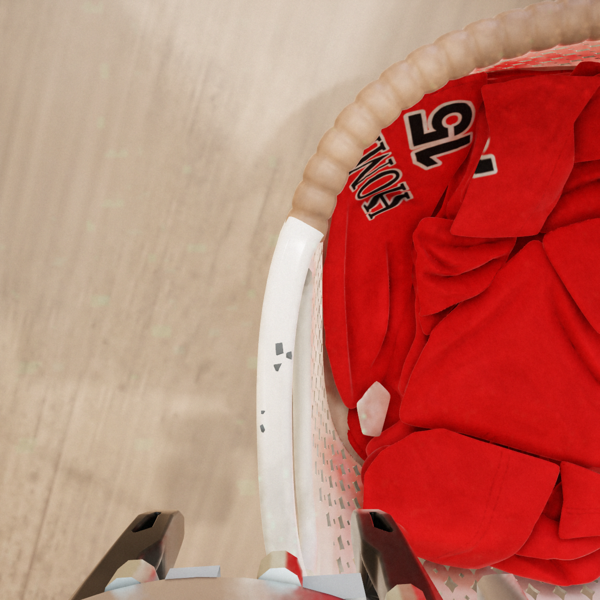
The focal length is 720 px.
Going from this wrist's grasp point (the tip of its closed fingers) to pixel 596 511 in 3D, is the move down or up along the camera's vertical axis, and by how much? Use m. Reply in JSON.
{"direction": "down", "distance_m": 0.024}

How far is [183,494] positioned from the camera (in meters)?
0.373

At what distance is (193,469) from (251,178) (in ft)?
0.498

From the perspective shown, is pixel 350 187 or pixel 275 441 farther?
pixel 350 187

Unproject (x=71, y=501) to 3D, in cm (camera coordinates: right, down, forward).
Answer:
(-11.9, 10.5, 37.4)

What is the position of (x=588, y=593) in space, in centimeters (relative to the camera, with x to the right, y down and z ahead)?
(15.6, 15.8, 38.9)

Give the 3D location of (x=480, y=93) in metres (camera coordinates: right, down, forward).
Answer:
(0.067, -0.077, 0.267)

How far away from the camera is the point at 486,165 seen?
0.862 feet

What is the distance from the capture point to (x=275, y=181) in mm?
327

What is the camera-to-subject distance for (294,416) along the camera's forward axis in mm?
228

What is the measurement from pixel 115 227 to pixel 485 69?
0.176 meters

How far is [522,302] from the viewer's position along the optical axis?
0.284 meters

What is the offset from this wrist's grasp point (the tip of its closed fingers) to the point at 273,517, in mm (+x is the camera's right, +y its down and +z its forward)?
(0, 4, 24)

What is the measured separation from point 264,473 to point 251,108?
0.585 ft

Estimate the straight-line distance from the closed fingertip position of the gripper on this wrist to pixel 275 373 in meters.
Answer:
0.040

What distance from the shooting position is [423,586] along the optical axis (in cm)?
13.0

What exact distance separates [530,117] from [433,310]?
0.275ft

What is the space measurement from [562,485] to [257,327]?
152 millimetres

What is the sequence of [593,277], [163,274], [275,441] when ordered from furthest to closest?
[163,274] → [593,277] → [275,441]

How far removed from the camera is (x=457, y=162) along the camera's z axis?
11.25 inches

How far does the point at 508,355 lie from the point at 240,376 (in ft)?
0.439

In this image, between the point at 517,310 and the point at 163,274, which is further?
the point at 163,274

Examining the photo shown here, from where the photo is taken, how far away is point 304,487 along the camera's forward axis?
234 millimetres

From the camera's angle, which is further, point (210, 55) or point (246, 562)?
point (246, 562)

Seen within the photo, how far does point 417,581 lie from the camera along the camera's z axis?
133mm

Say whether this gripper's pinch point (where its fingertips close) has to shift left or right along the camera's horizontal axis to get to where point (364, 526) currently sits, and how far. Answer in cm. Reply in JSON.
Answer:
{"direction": "right", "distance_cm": 2.2}

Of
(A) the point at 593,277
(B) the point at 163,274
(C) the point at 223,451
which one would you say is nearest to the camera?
(A) the point at 593,277
